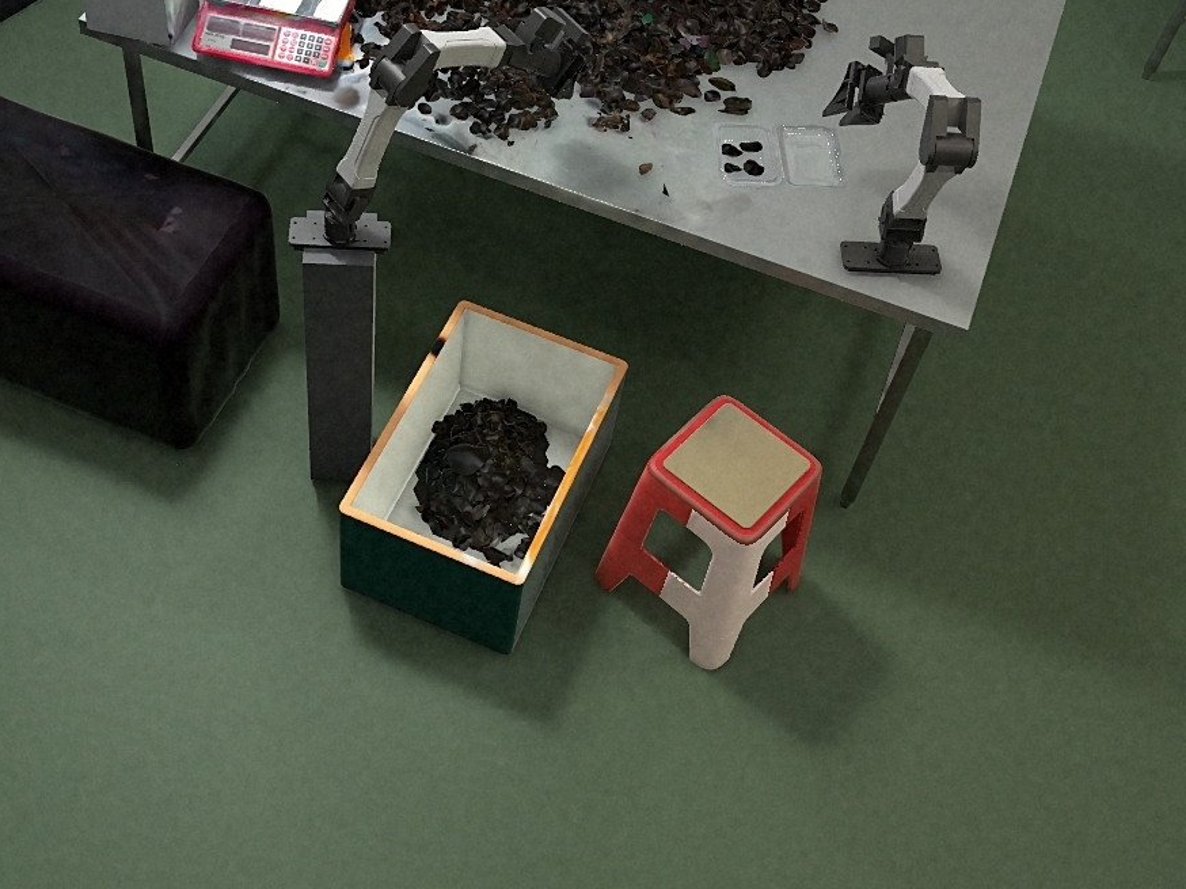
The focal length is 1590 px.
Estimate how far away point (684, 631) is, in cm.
355.5
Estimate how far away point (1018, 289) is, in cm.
424.8
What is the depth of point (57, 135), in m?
3.713
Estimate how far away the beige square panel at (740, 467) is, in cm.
328.3
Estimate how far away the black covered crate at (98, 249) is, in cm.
380.5
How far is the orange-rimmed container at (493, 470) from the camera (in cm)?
359.9
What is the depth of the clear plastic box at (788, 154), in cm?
340.7
